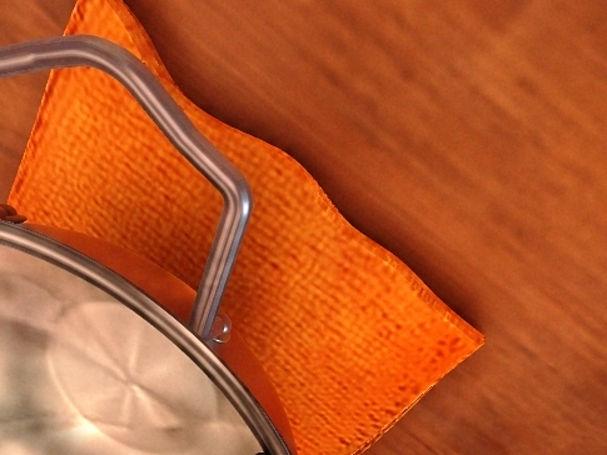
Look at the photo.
Measured from the camera, pixel (326,220) is eleven centimetres away.
The Euclidean distance from pixel (53,306) to pixel (394,270) measures seven centimetres.
Out of pixel (394,270) and pixel (59,256), the one further from the camera is pixel (394,270).
